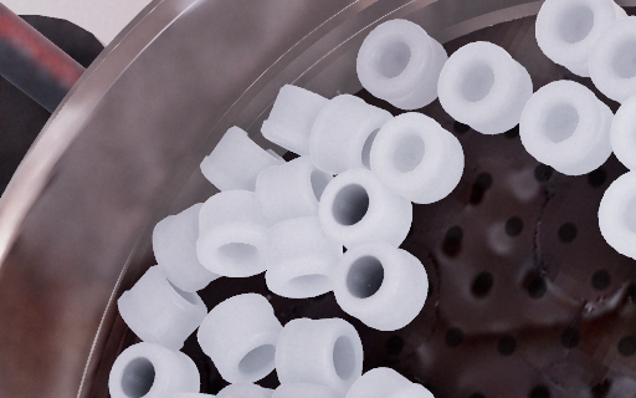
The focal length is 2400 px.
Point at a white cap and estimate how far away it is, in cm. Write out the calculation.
Position in the image: (393, 277)
Endpoints: (336, 267), (423, 303)
Apparent size = √((423 − 336)² + (303 − 267)²) = 94 px
Actual size ≈ 2.7 cm
Depth = focal length × actual size ÷ apparent size = 2400 × 2.7 ÷ 94 = 68.9 cm
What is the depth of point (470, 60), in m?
0.681
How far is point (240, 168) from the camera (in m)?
0.710
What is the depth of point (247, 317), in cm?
69.4
